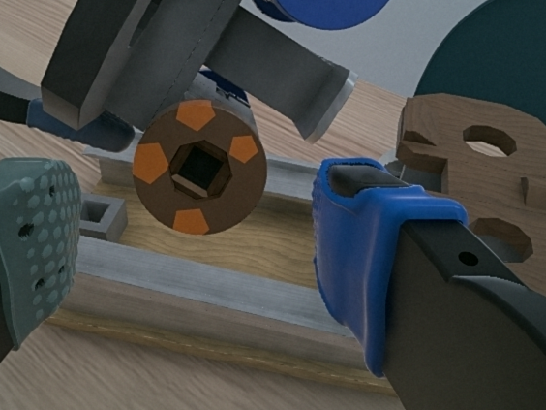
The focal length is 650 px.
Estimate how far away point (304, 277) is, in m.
0.34
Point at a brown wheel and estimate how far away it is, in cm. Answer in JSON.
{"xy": [212, 155], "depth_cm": 16.1}
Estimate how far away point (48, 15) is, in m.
0.61
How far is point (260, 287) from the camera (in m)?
0.30
